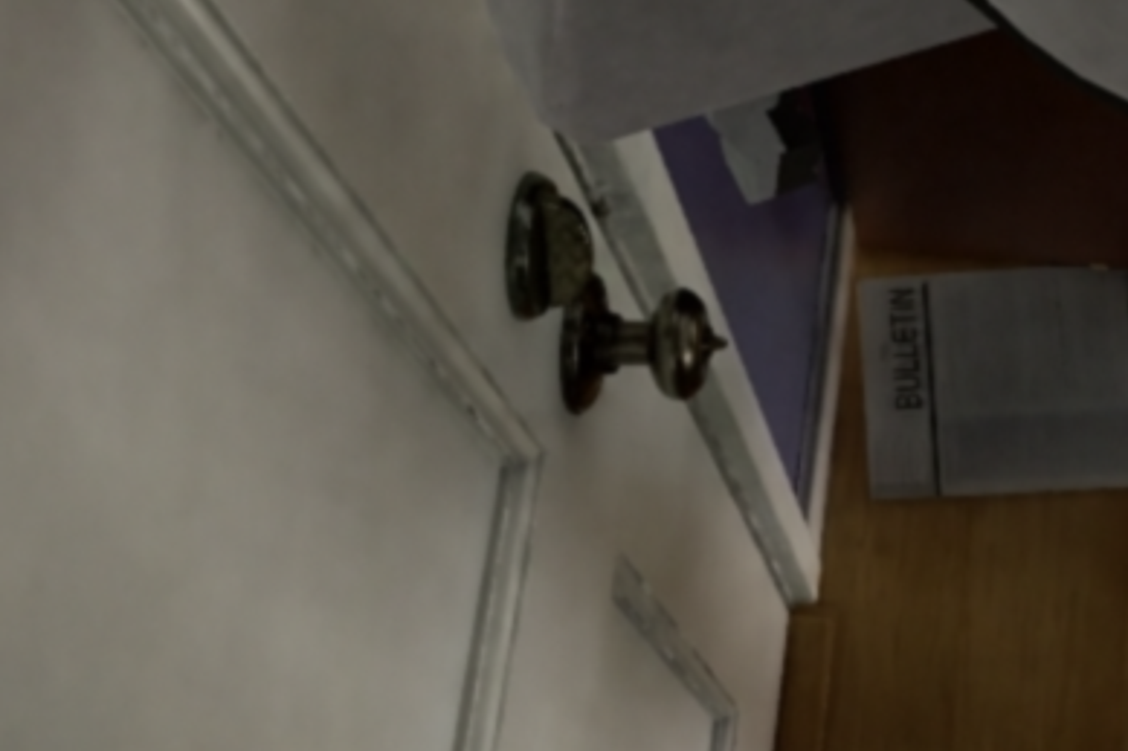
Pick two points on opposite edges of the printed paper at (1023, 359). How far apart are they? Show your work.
Physical size ≈ 21.2 cm
Edge pixels: (1019, 267), (1031, 492)
Apparent size = √((1031 - 1019)² + (492 - 267)²) = 225 px
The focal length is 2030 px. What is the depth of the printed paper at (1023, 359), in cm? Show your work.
Distance = focal length · physical size / apparent size = 2030 · 21.2 / 225 = 191.3 cm
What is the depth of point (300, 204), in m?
0.637
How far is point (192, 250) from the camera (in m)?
0.574
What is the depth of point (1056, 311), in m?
1.863
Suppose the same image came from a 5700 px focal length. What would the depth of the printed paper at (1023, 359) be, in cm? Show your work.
Distance = focal length · physical size / apparent size = 5700 · 21.2 / 225 = 537.1 cm
